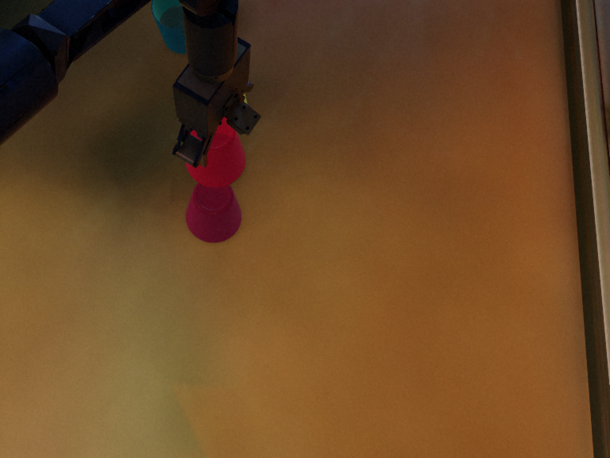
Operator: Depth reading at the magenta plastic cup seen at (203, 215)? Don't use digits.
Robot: one hundred centimetres
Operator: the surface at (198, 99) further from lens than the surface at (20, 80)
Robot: yes
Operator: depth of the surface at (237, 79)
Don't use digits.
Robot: eighty-one centimetres
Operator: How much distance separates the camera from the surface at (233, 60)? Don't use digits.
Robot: seventy-three centimetres
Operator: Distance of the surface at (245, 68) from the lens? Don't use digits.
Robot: eighty-one centimetres
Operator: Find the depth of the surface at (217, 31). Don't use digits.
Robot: sixty-six centimetres
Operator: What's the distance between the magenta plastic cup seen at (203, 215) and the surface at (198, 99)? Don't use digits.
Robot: twenty-seven centimetres
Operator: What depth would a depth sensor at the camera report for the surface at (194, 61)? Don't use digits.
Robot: seventy-two centimetres
